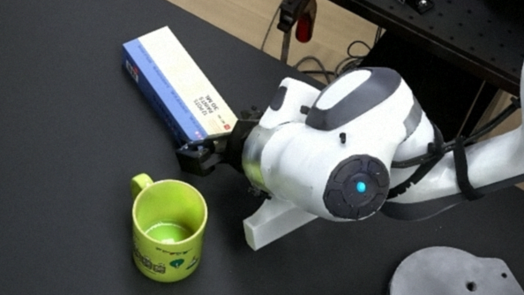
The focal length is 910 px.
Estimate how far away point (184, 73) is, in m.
1.24
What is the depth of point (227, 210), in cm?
116.0
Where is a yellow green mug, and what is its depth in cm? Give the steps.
Location: (160, 258)
Edges: (168, 179), (171, 281)
Span in pixels = sqrt((171 - 168)^2 + (281 - 179)^2) = 102 px
Actual span: about 12.4 cm
Depth = focal length * actual span / span in pixels = 910 * 12.4 / 102 = 110.6 cm
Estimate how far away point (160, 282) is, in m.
1.09
